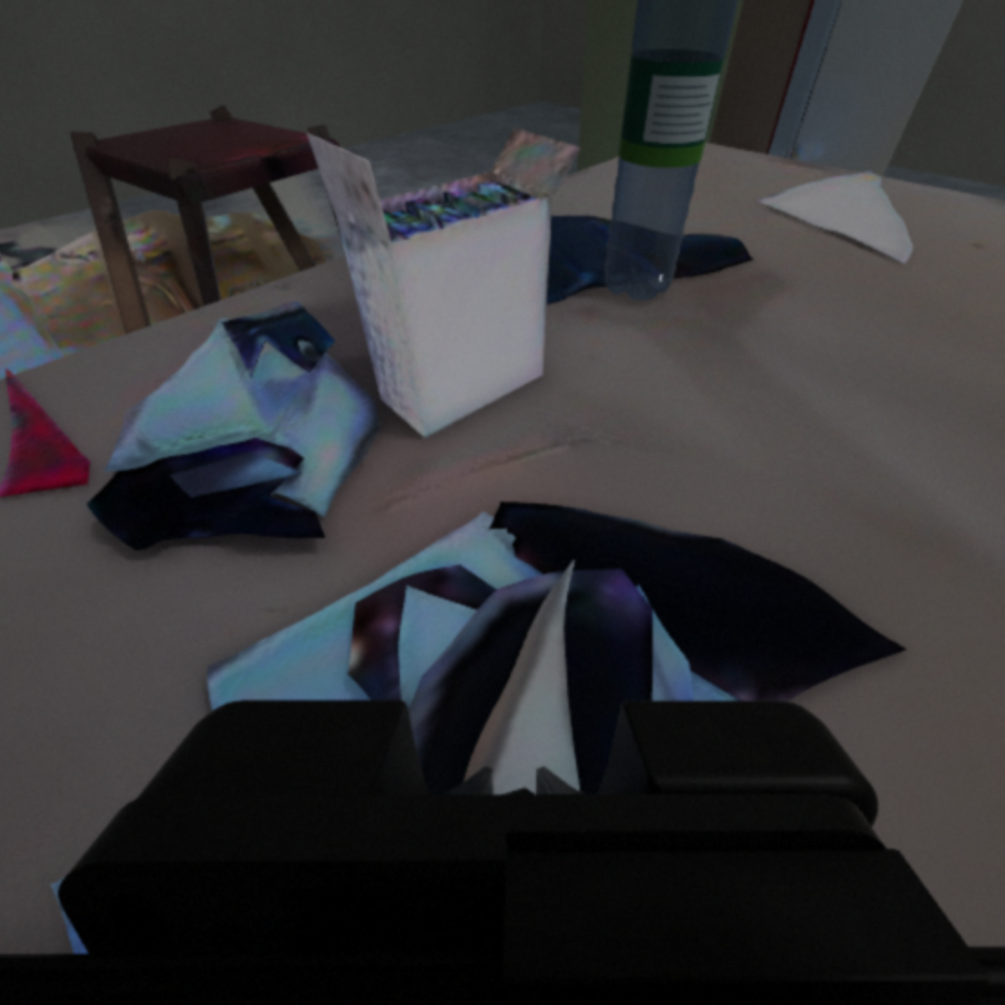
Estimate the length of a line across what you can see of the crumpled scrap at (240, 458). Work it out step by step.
Physical span ≈ 16.1 cm
Edge pixels: (151, 546), (337, 363)
Apparent span = √((337 − 151)² + (546 − 363)²) = 261 px
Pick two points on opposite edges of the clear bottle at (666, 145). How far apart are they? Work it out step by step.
Physical span ≈ 6.5 cm
Edge pixels: (619, 135), (703, 153)
Apparent span = √((703 − 619)² + (153 − 135)²) = 86 px
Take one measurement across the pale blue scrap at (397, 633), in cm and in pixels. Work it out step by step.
Physical span ≈ 6.4 cm
Edge pixels: (359, 685), (447, 567)
Apparent span = √((447 − 359)² + (685 − 567)²) = 147 px
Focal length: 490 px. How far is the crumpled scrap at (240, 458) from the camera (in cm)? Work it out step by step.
Depth = focal length × physical span / apparent span = 490 × 16.1 / 261 = 30.2 cm
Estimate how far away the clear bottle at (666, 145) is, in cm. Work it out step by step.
Depth = focal length × physical span / apparent span = 490 × 6.5 / 86 = 37.0 cm
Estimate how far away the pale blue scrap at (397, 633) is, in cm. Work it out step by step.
Depth = focal length × physical span / apparent span = 490 × 6.4 / 147 = 21.3 cm
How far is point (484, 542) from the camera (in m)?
0.25
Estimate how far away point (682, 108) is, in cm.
34.0
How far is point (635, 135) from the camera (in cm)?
36.2
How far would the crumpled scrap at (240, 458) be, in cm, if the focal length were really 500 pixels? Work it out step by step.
Depth = focal length × physical span / apparent span = 500 × 16.1 / 261 = 30.8 cm
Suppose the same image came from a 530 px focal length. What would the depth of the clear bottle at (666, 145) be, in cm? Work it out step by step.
Depth = focal length × physical span / apparent span = 530 × 6.5 / 86 = 40.1 cm
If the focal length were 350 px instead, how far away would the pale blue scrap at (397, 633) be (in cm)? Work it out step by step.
Depth = focal length × physical span / apparent span = 350 × 6.4 / 147 = 15.2 cm
